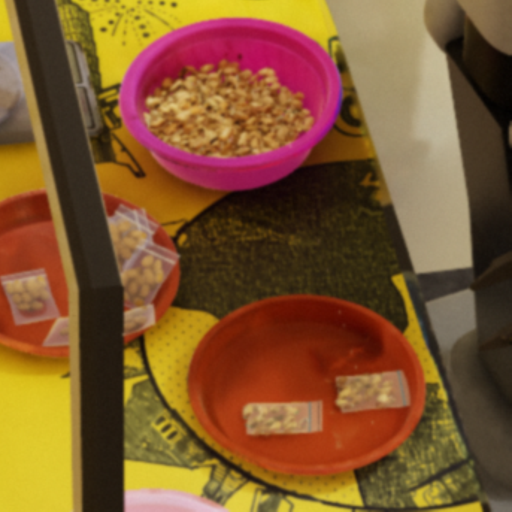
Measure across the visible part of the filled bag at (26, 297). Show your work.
Actual span ~ 4.6 cm
Edges: (10, 303), (50, 290)
Span in the image = sqrt((50 - 10)**2 + (303 - 290)**2) = 42 px
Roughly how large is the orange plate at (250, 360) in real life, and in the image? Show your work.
Actual span ~ 24.8 cm
Edges: (186, 385), (425, 385)
Span in the image = 425 - 186 = 239 px
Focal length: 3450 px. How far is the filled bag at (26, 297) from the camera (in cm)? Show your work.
Depth = focal length * actual span / span in the image = 3450 * 4.6 / 42 = 377.9 cm
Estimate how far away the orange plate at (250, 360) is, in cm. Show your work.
Depth = focal length * actual span / span in the image = 3450 * 24.8 / 239 = 358.0 cm
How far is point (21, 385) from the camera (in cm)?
364.5
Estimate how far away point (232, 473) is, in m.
3.551
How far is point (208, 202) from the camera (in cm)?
383.6
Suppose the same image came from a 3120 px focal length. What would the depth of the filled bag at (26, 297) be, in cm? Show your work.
Depth = focal length * actual span / span in the image = 3120 * 4.6 / 42 = 341.7 cm
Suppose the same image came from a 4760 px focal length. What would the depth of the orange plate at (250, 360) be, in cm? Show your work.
Depth = focal length * actual span / span in the image = 4760 * 24.8 / 239 = 493.9 cm
